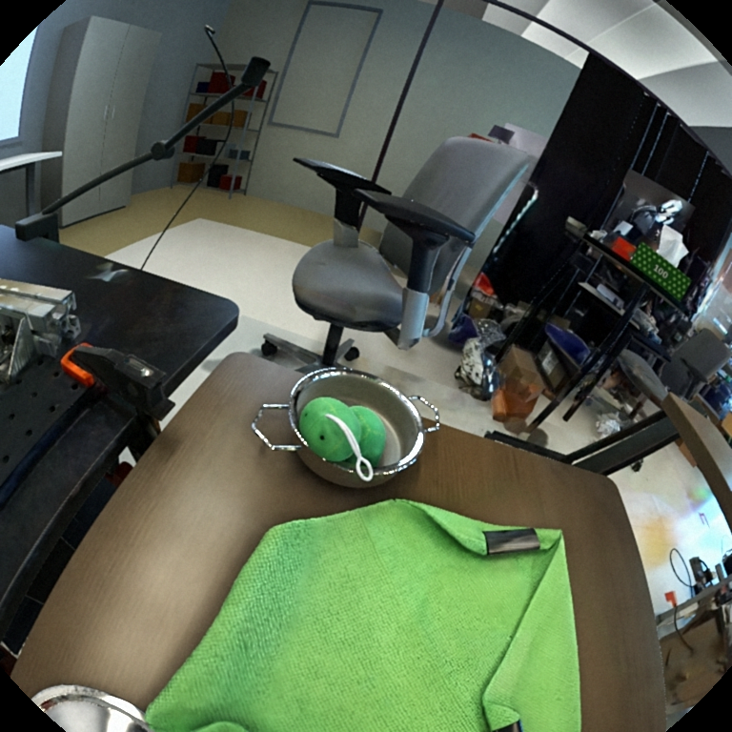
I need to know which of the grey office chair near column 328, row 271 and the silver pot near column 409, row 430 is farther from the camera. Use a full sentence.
Of the two, the grey office chair near column 328, row 271 and the silver pot near column 409, row 430, the farther is the grey office chair.
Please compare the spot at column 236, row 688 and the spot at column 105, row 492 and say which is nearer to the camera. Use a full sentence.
Comparing how far the spot at column 236, row 688 and the spot at column 105, row 492 are from the camera, the nearer is the spot at column 236, row 688.
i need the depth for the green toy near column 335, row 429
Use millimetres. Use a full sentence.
Seen from the camera, the green toy near column 335, row 429 lies at a depth of 179 mm.
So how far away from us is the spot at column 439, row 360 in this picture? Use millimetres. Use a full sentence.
The camera sees the spot at column 439, row 360 at a depth of 1801 mm.
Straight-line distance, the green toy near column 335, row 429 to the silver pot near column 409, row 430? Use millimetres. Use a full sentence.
The actual distance between the green toy near column 335, row 429 and the silver pot near column 409, row 430 is close to 84 mm.
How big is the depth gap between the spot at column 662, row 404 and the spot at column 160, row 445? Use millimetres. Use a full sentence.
The spot at column 662, row 404 is farther from the camera than the spot at column 160, row 445 by 39 mm.
